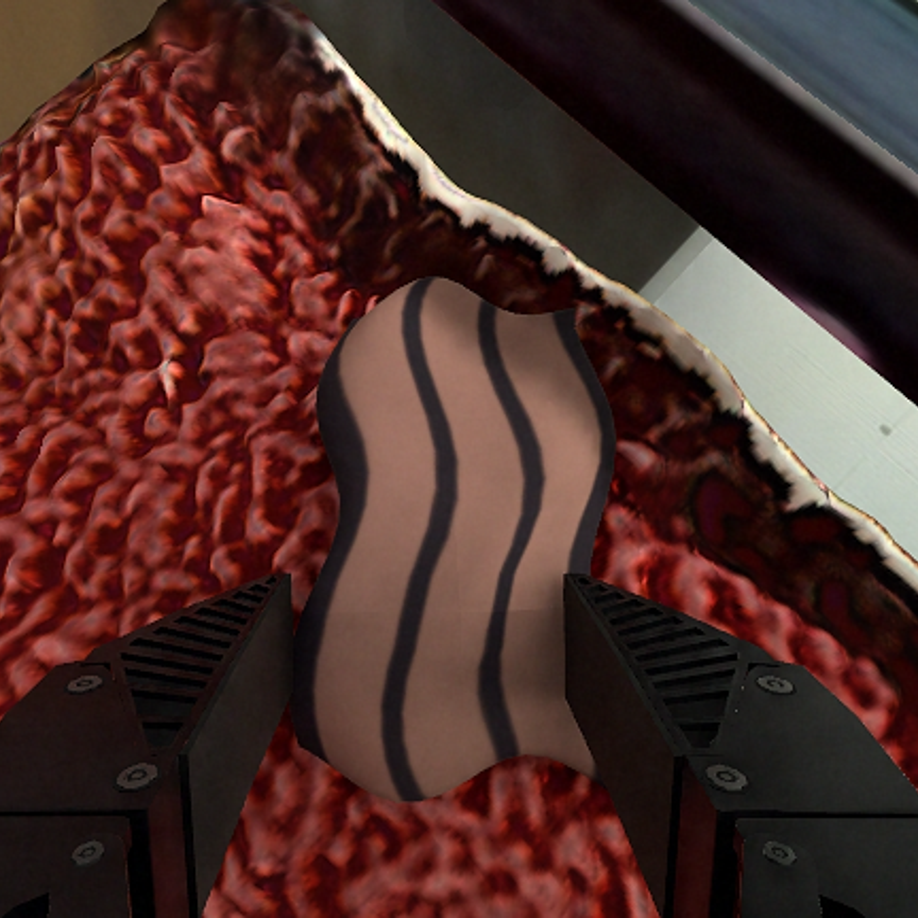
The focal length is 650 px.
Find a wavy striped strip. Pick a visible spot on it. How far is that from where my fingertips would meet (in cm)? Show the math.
Where the fingertips would meet: at (427, 621), depth: about 15.2 cm
Wavy striped strip: at (415, 638), depth: about 13.8 cm
Ahead = object depth - fingertip depth = 13.8 - 15.2 = -1.4 cm
Right of the fingertips: about -0.3 cm
Down from the fingertips: about 0.0 cm
Straight-line distance = sqrt(ahead^2 + right^2 + down^2) = sqrt((-1.4)^2 + (-0.3)^2 + 0.0^2) = 1.4 cm
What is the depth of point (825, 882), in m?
0.062
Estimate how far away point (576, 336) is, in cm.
17.4
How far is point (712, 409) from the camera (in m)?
0.174
